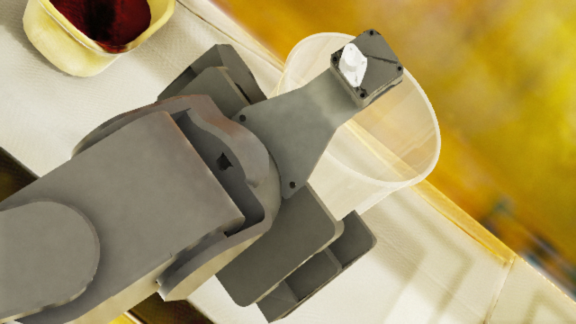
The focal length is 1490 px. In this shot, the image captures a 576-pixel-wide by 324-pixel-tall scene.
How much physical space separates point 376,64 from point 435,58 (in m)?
0.310

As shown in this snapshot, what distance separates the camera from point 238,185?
65.8cm

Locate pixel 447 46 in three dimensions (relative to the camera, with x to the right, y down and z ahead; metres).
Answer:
(0.104, -0.075, 0.967)

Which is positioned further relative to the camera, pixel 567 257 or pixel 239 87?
pixel 567 257

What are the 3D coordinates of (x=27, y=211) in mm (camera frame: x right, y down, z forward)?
(-103, 19, 586)

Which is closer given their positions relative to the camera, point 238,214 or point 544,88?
point 238,214

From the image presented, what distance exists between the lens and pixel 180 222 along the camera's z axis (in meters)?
0.609

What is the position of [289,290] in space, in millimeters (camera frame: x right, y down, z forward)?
(1, 63, 729)

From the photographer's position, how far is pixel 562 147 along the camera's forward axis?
97.8 cm

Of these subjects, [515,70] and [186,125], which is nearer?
[186,125]

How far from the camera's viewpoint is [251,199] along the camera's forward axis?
656 millimetres

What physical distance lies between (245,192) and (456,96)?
360mm

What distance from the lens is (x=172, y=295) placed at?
0.633 meters

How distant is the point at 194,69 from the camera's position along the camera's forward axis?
73.6 cm

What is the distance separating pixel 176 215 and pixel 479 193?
17.81 inches

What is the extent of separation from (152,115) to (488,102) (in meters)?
0.401

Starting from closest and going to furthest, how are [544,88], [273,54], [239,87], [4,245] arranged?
[4,245]
[239,87]
[544,88]
[273,54]

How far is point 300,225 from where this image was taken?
0.702 m

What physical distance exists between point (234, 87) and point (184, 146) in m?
0.088

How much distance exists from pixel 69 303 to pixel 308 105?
16.3 cm

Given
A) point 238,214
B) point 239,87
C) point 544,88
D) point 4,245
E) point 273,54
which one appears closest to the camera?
point 4,245

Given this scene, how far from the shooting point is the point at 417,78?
0.991 meters

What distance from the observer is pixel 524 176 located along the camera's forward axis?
3.293ft
